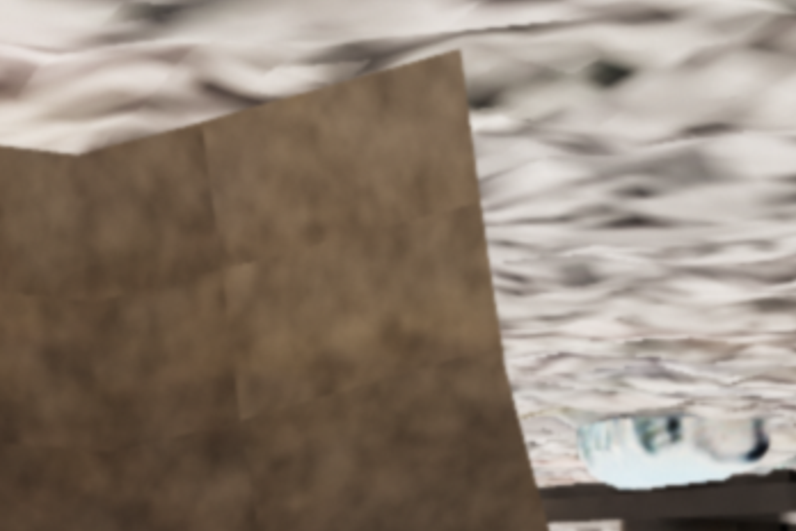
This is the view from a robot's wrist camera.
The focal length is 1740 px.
The pale blue foam scrap is at a depth of 439 millimeters.
In real life, the pale blue foam scrap is about 50 millimeters long.
